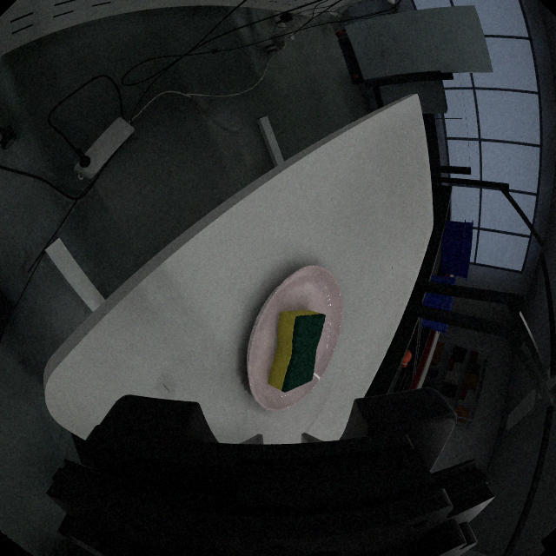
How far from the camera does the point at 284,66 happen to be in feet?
3.90

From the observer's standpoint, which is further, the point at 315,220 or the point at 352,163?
the point at 352,163

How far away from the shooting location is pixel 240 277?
23.7 centimetres

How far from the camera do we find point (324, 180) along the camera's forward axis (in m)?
0.32

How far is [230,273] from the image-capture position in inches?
8.98

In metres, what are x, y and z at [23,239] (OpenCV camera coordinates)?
(-0.771, -0.117, 0.525)

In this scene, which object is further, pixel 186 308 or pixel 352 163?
pixel 352 163

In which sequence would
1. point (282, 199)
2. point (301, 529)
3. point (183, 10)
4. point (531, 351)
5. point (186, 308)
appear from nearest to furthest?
point (301, 529), point (186, 308), point (282, 199), point (183, 10), point (531, 351)

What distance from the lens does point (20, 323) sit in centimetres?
53.8

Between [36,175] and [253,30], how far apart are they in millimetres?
1263

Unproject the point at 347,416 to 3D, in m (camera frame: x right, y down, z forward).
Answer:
(0.169, 0.335, 0.560)

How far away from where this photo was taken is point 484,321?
0.79 metres

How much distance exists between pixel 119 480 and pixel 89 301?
0.89 meters

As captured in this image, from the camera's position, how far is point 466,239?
1.30 meters

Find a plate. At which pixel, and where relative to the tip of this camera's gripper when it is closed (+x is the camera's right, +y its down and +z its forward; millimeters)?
(312, 281), offset (40, -93, 185)

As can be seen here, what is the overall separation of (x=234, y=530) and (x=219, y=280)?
0.20 m

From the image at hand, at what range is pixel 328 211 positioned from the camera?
333mm

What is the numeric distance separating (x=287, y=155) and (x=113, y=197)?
948mm
